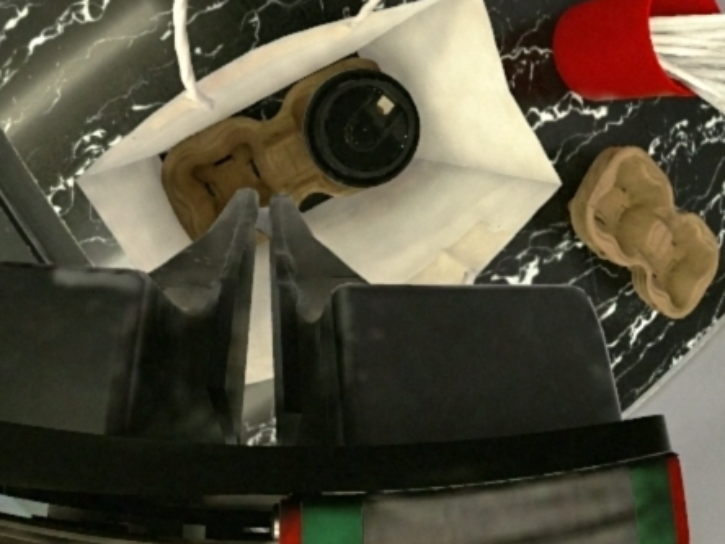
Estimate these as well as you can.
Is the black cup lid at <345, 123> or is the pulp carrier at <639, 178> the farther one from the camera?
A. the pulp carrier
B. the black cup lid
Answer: A.
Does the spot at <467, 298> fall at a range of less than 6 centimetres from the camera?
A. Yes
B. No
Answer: A.
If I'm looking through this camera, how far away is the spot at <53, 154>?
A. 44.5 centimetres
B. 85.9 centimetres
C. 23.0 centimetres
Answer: A.
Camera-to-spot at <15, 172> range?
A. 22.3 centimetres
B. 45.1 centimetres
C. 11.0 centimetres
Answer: B.
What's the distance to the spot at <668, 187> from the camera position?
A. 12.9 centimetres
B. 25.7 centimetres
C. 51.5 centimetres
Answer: C.
